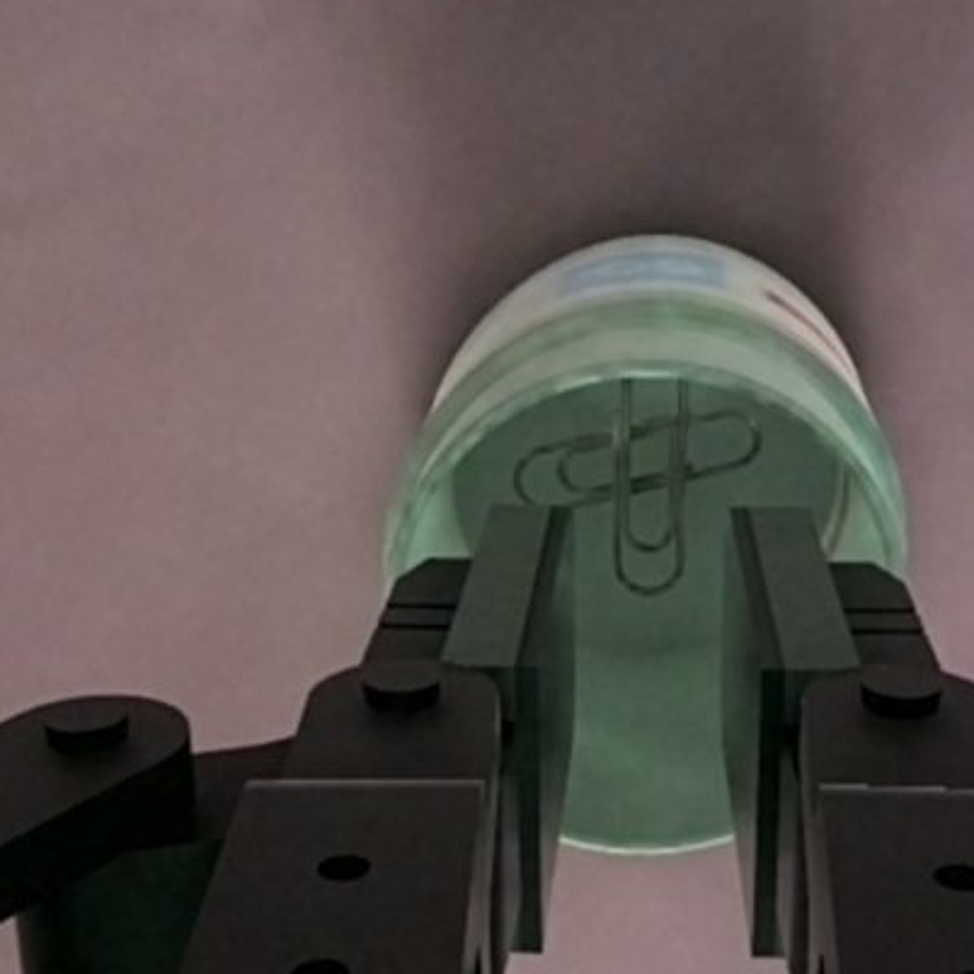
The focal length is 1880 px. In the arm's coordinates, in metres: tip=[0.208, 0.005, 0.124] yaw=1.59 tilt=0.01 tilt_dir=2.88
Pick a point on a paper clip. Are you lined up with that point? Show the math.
Paper clip: at (679, 447)
Where the gripper would land: (649, 462)
Error right in the picture ≈ 0.003 m
Error up in the picture ≈ 0.003 m
Picture right, in the arm's axes = (cos(yaw), sin(yaw)) = (cos(1.59), sin(1.59)) = (-0.019, 1.000)
Picture up, in the arm's axes = (-sin(yaw), cos(yaw)) = (-1.000, -0.019)
Move = error right × picture right + error up × picture up = 0.003 × (-0.019, 1.000) + 0.003 × (-1.000, -0.019) = (-0.003, 0.003) m
Goal = tip + move = (0.208, 0.005) + (-0.003, 0.003) = (0.205, 0.008) m
Distance to move = √((-0.003)² + 0.003²) = 0.004 m
Lined up (within 0.02 m)? 0.004 < 0.02, so yes
